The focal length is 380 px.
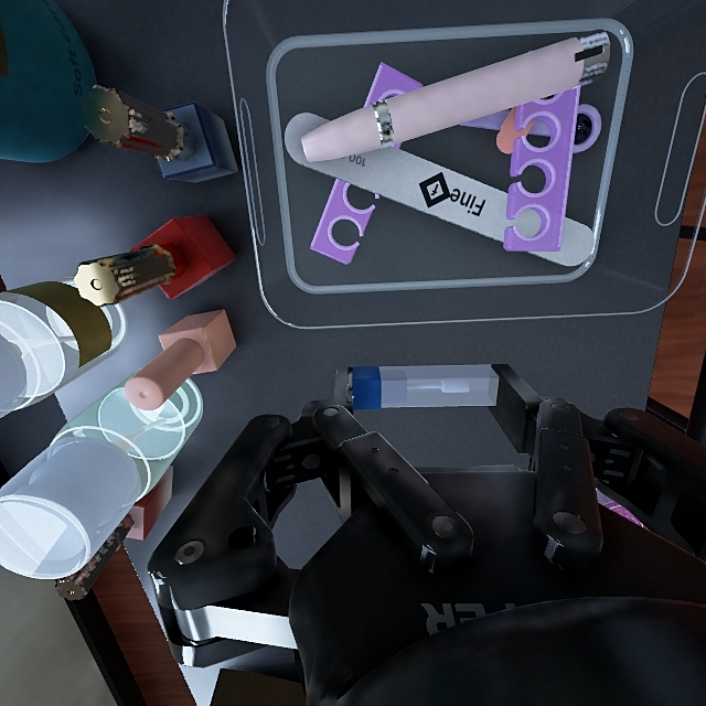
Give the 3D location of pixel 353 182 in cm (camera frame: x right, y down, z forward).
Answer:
(0.0, -8.7, 19.3)

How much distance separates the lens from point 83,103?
4.59 inches

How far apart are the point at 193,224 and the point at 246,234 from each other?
34 millimetres

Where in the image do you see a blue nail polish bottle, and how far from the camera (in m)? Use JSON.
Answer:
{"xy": [211, 156], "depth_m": 0.170}

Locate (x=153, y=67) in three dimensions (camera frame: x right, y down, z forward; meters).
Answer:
(-0.099, -0.142, 0.189)

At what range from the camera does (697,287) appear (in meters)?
0.976

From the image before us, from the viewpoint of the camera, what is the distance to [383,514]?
8.6 centimetres

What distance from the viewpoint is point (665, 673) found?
0.034 m

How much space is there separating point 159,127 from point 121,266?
0.169 feet

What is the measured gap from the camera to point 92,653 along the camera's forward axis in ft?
4.565

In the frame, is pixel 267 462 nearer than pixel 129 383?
Yes

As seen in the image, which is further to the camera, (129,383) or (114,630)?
(114,630)

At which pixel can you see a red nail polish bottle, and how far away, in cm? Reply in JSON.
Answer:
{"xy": [194, 232], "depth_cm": 18.8}

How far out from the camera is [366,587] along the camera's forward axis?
0.228 ft

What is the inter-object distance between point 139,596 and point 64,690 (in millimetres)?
317

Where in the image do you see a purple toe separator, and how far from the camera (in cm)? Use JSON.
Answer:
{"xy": [524, 152], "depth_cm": 18.7}

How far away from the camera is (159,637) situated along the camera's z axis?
1.483 meters

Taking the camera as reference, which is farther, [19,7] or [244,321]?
[244,321]

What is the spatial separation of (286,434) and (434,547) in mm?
58

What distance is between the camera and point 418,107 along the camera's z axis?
16.7 cm
